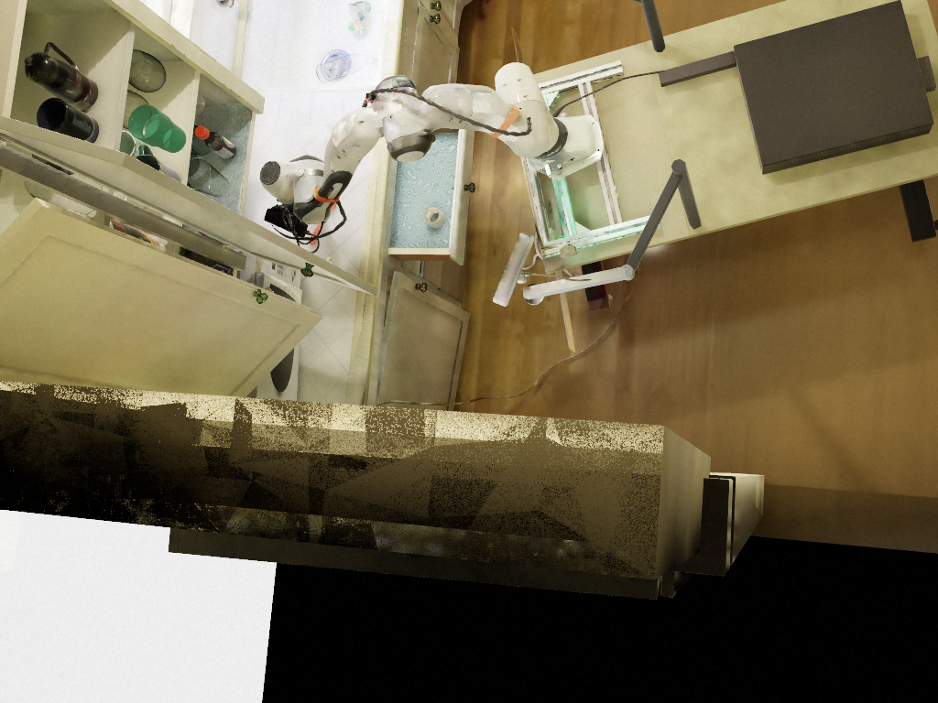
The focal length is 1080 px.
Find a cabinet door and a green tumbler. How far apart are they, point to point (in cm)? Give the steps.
Cabinet door: at (403, 369), depth ≈ 346.5 cm
Green tumbler: at (142, 126), depth ≈ 262.5 cm
Difference in the image plane ≈ 83.7 cm
Depth difference = 346.5 - 262.5 = 84.0 cm
Total distance = sqrt(difference in the image plane^2 + depth difference^2) = sqrt(83.7^2 + 84.0^2) = 118.6 cm
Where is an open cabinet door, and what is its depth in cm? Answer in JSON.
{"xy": [124, 176], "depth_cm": 197.8}
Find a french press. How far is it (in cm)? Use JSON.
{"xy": [84, 98], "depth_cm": 239.4}
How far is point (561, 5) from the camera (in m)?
4.125
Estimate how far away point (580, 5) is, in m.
4.104
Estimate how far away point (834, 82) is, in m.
2.939
